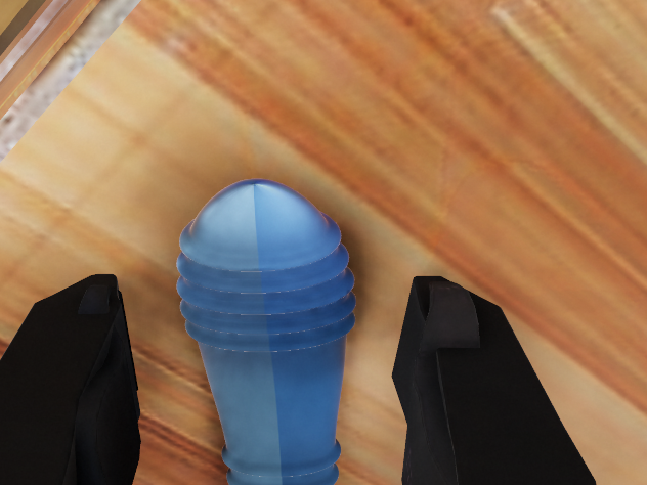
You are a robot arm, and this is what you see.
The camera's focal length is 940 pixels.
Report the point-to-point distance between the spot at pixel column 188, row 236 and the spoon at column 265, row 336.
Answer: ~0.023 metres
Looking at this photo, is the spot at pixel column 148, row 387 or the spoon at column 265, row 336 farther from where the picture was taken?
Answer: The spot at pixel column 148, row 387, it's more distant.
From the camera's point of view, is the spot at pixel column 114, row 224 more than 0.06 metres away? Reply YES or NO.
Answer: YES
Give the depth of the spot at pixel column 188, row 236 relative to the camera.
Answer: It's about 0.118 metres away.
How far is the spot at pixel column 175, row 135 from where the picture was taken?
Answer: Around 0.126 metres.
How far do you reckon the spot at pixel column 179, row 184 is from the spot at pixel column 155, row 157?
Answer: Close to 0.006 metres.
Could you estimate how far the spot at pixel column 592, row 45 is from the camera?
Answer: Somewhere near 0.118 metres.
